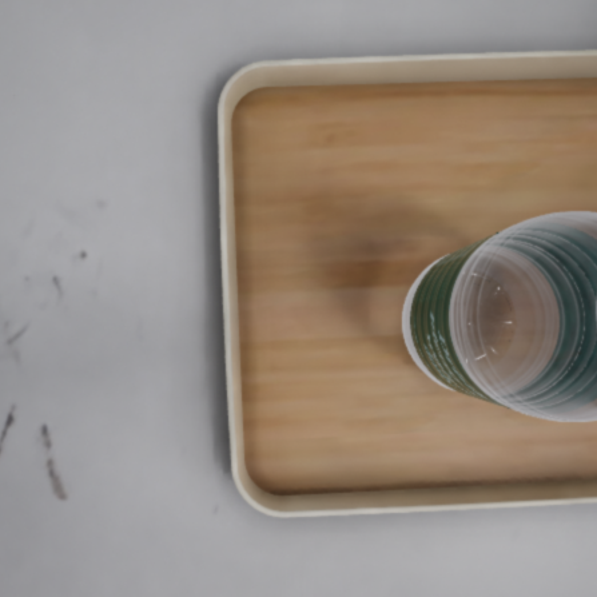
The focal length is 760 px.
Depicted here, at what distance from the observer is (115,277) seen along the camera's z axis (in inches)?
13.04

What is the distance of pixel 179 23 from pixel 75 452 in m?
0.19

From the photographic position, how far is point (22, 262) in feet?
1.08

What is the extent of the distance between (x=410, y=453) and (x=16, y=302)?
0.600ft

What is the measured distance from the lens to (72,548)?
32.5 centimetres

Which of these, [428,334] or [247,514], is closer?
[428,334]

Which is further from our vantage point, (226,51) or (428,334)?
(226,51)

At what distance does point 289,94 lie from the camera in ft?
1.09

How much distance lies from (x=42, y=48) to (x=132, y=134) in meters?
0.06

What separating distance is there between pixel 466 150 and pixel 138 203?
0.15 metres

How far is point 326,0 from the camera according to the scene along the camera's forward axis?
0.34m

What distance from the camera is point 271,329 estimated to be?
32.8cm

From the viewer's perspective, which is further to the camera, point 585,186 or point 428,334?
point 585,186

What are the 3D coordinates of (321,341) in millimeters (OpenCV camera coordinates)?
(10, 19, 329)

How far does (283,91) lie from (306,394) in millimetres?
133

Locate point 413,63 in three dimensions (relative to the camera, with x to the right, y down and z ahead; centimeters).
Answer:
(4.8, -9.9, 31.8)

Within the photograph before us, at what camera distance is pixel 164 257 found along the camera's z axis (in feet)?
1.09

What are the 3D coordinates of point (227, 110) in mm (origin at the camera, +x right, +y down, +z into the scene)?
(-30, -80, 320)

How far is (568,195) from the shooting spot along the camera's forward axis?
337 millimetres

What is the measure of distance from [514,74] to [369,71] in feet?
0.21

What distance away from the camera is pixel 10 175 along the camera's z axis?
13.05 inches
